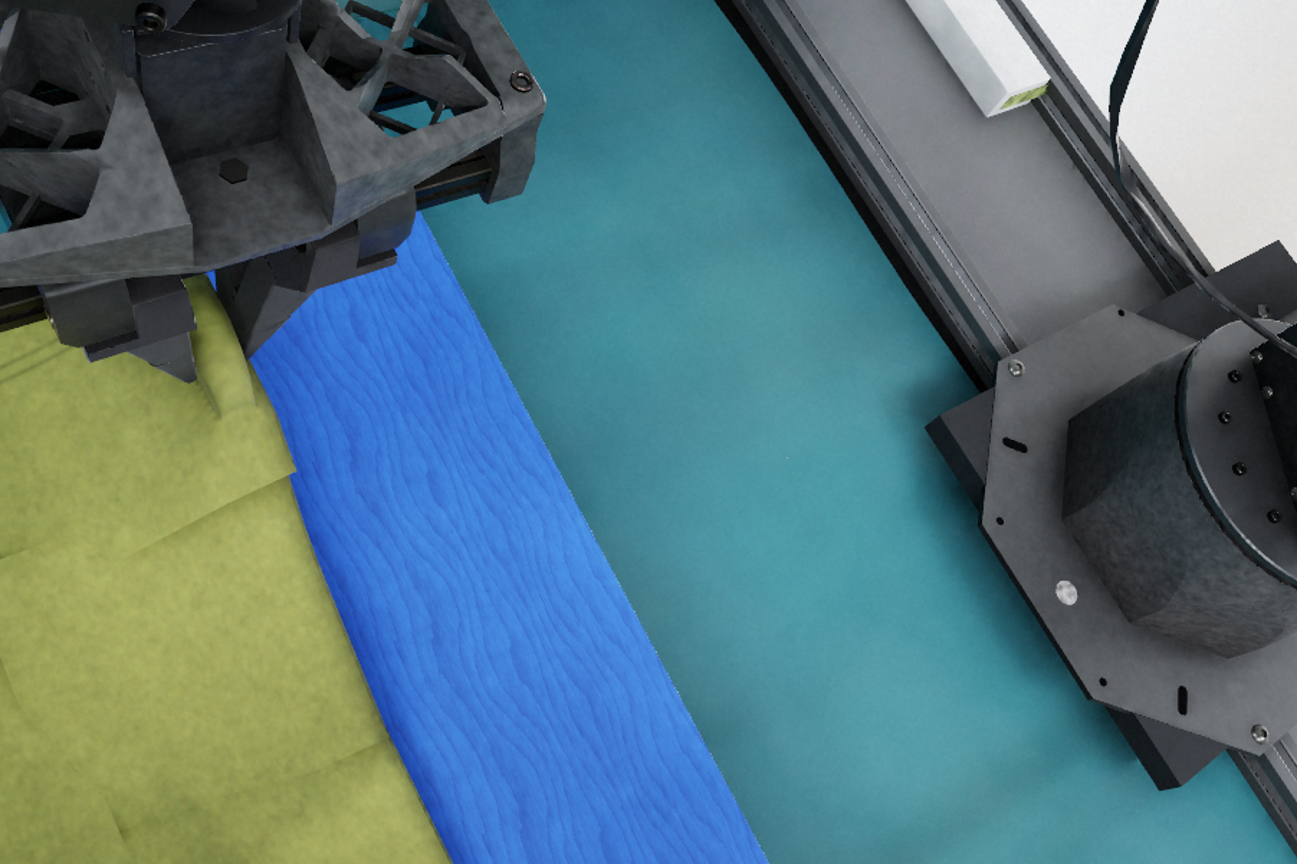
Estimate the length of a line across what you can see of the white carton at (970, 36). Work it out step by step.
True span: about 4.1 cm
Endpoints: (943, 55), (1005, 13)
Apparent span = sqrt((1005 - 943)^2 + (55 - 13)^2) = 75 px
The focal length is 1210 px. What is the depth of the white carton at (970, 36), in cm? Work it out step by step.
Depth = focal length * true span / apparent span = 1210 * 4.1 / 75 = 66.1 cm
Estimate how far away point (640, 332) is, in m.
0.535
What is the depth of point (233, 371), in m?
0.327
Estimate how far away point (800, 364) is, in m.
0.558
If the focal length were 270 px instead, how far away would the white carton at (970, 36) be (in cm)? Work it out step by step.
Depth = focal length * true span / apparent span = 270 * 4.1 / 75 = 14.8 cm
